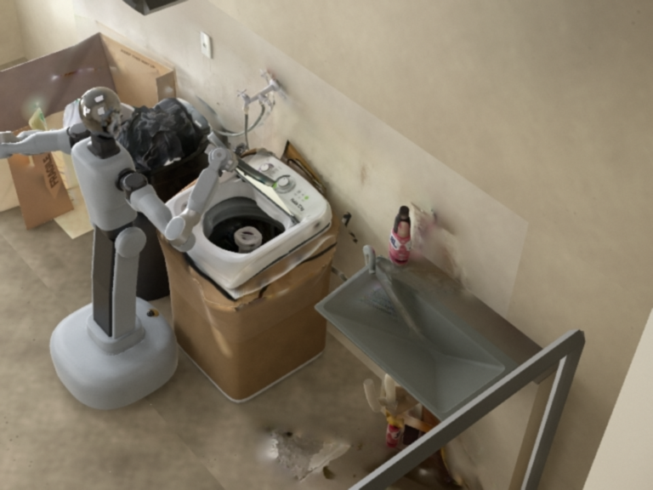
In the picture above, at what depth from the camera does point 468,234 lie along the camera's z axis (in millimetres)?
3924

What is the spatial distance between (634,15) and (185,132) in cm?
253.7

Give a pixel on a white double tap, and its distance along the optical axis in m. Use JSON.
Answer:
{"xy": [274, 84], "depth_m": 4.534}

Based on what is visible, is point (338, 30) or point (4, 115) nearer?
point (338, 30)

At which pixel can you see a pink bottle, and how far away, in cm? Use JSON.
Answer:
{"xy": [396, 241], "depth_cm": 407.8}

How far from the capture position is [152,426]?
4.71 metres

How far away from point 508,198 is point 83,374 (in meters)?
2.20

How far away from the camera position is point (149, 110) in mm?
4847

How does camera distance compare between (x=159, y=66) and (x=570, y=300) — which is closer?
(x=570, y=300)

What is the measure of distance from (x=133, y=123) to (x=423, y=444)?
2.76 m

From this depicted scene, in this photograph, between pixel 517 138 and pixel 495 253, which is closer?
pixel 517 138

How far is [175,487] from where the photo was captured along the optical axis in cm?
446.1

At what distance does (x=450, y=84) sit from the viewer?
362.8 cm

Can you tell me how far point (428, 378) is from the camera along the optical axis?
12.583 feet

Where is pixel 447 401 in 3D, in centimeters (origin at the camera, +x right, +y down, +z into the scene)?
(45.5, 58.9, 368.7)

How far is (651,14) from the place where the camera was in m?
2.83

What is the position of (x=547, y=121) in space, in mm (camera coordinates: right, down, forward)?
(747, -419, 3327)

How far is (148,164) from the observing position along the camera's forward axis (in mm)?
4768

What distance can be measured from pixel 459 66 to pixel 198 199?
112.2cm
